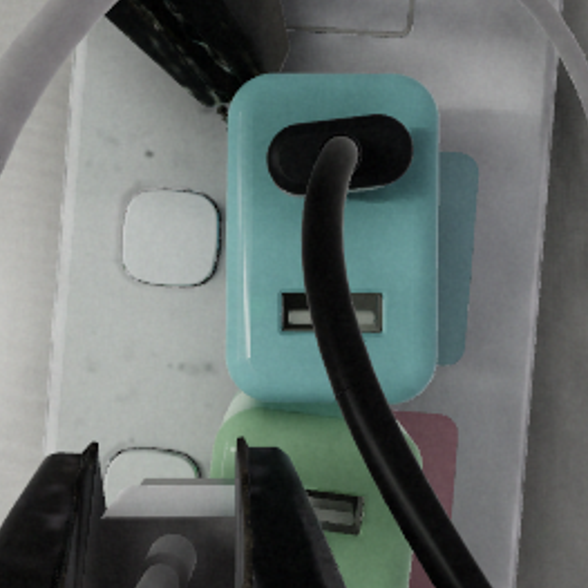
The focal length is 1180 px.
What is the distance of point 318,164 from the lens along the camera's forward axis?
10.8cm

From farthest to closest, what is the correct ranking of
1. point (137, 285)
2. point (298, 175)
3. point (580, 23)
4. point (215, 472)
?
point (580, 23), point (137, 285), point (215, 472), point (298, 175)

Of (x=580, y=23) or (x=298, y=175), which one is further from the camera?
(x=580, y=23)

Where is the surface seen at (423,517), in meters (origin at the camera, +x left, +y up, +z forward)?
(-0.009, -0.016, 0.087)

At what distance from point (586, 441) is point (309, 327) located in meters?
0.089

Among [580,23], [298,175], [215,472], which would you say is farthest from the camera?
[580,23]

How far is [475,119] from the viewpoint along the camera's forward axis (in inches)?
7.44

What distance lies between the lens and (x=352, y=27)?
7.43 inches

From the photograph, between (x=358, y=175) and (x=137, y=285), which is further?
(x=137, y=285)

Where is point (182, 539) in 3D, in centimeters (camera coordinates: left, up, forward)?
(1.0, -2.2, 10.4)

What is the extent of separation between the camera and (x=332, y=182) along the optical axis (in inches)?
4.12

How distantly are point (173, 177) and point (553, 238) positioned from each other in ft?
0.242

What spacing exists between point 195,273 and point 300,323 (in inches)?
1.81

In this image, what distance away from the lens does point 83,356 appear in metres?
0.189

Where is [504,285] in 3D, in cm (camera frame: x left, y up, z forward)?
(-3.3, 0.1, 19.0)

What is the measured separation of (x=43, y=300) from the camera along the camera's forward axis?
0.217 m

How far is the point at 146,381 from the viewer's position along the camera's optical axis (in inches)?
7.44

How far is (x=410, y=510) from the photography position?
87 mm

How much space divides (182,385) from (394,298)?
57 millimetres

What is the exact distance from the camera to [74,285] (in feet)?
0.618

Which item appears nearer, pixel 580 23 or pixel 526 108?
pixel 526 108
